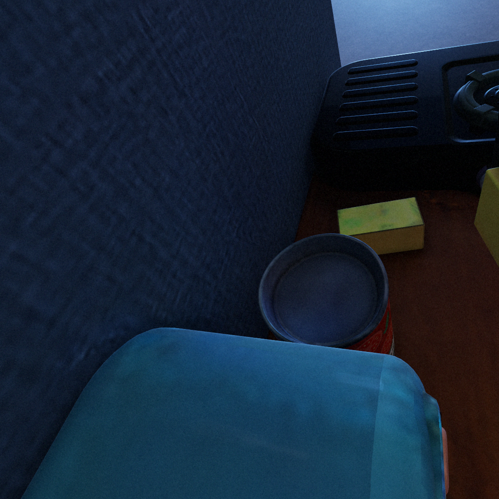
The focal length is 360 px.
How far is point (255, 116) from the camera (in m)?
0.244
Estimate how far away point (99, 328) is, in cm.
12.6
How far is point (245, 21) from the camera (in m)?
0.227
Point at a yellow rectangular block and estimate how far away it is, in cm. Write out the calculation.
Location: (397, 227)
Opposite edges: (377, 203), (386, 253)
Span in the image = √((386 − 377)² + (253 − 203)²) = 51 px
Real span ≈ 4.0 cm
Distance from the camera = focal length × real span / span in the image = 360 × 4.0 / 51 = 28.2 cm
